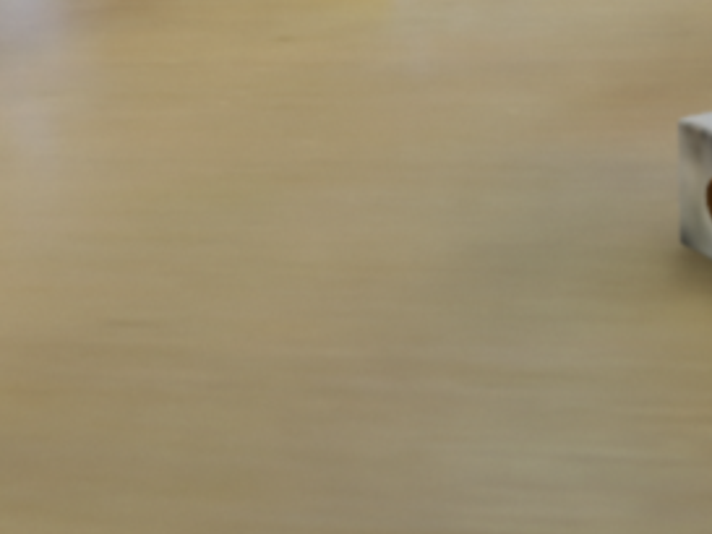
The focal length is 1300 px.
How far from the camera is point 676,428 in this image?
17.9 cm

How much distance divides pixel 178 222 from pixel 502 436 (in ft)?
0.406

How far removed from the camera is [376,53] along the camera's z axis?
0.433m

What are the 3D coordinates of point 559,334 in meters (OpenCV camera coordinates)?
(0.034, 0.011, 0.212)

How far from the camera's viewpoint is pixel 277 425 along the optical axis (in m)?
0.194

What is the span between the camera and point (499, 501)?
167 mm

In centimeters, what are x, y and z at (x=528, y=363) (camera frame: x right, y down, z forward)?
(2.7, 1.5, 20.4)

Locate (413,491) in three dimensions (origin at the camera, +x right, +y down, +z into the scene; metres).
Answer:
(0.008, 0.030, 0.172)

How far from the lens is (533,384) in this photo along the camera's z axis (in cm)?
19.7

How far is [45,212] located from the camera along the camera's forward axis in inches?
11.94

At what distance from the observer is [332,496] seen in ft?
0.570

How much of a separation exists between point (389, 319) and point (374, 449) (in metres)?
0.045

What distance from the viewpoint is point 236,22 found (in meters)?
0.510

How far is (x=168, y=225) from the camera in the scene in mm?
286
